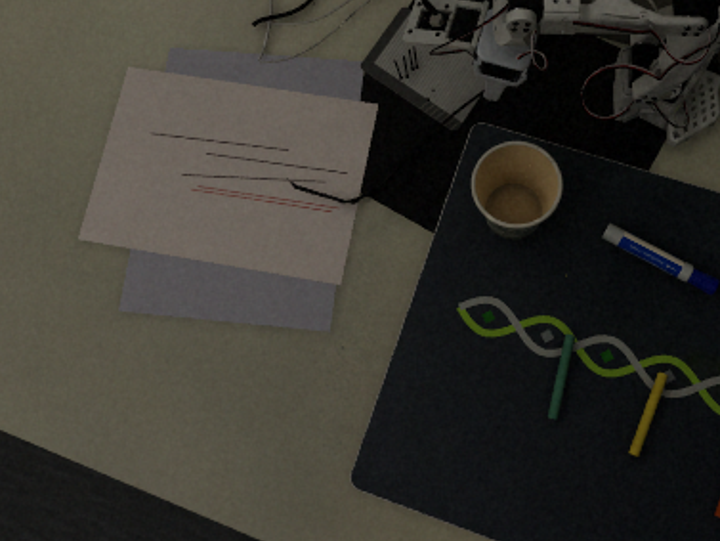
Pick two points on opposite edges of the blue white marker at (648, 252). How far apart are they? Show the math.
True size ≈ 9.0 cm
Edge pixels: (605, 230), (691, 274)
Apparent size = √((691 - 605)² + (274 - 230)²) = 97 px
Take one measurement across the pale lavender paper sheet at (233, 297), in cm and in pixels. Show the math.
True size ≈ 21.6 cm
Edge pixels: (124, 279), (331, 314)
Apparent size = √((331 - 124)² + (314 - 279)²) = 210 px
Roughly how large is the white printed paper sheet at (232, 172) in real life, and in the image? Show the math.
True size ≈ 27.8 cm
Edge pixels: (103, 150), (358, 194)
Apparent size = √((358 - 103)² + (194 - 150)²) = 259 px
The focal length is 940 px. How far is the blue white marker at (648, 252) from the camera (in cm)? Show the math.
Distance from the camera = focal length × true size / apparent size = 940 × 9.0 / 97 = 87.2 cm
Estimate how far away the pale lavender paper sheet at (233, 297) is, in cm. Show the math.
Distance from the camera = focal length × true size / apparent size = 940 × 21.6 / 210 = 96.7 cm
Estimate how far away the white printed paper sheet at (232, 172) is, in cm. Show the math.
Distance from the camera = focal length × true size / apparent size = 940 × 27.8 / 259 = 100.9 cm
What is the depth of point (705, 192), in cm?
94.0
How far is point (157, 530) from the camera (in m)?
1.595
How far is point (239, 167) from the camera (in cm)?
98.1
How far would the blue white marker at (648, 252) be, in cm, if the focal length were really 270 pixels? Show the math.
Distance from the camera = focal length × true size / apparent size = 270 × 9.0 / 97 = 25.1 cm
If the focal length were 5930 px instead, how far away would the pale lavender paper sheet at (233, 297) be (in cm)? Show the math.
Distance from the camera = focal length × true size / apparent size = 5930 × 21.6 / 210 = 609.9 cm
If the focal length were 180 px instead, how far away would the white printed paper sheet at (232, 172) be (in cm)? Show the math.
Distance from the camera = focal length × true size / apparent size = 180 × 27.8 / 259 = 19.3 cm
